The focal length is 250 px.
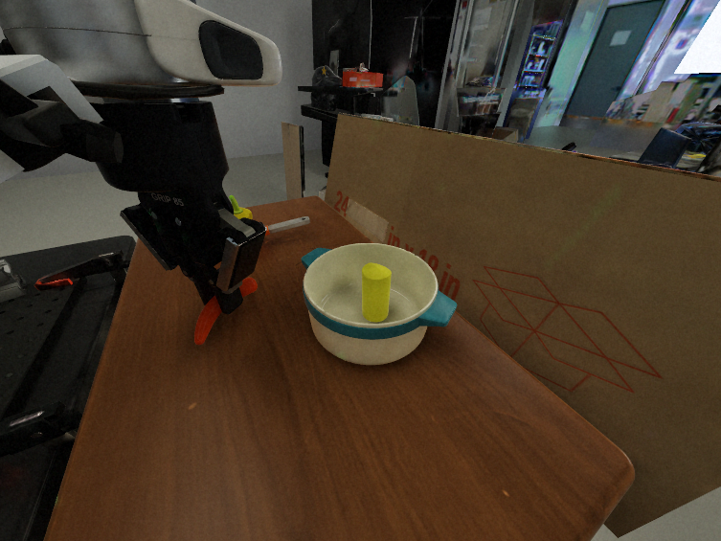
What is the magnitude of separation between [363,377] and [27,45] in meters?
0.26

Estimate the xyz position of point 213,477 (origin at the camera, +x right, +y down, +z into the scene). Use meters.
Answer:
(-0.092, 0.128, 0.157)

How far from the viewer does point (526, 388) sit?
8.10 inches

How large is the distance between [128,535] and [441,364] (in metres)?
0.22

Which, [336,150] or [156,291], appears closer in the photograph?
[156,291]

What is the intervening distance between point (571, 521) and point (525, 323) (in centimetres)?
14.8

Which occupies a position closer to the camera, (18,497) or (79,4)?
(79,4)

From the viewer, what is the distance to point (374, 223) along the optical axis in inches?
16.95

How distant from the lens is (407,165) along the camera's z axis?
349 millimetres

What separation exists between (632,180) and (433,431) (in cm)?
21.9

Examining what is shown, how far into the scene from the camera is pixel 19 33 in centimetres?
11.0

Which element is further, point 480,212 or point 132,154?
point 480,212

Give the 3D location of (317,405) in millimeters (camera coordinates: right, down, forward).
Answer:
(-33, 103, 193)

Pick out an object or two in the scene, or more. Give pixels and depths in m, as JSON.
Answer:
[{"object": "yellow cylinder", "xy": [372, 293], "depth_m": 0.235}, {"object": "white pot", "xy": [412, 291], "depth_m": 0.281}]

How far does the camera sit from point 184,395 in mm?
198

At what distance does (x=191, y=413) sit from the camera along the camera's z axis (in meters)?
0.19

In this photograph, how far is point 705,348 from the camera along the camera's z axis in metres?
0.16

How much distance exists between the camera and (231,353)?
0.23 m
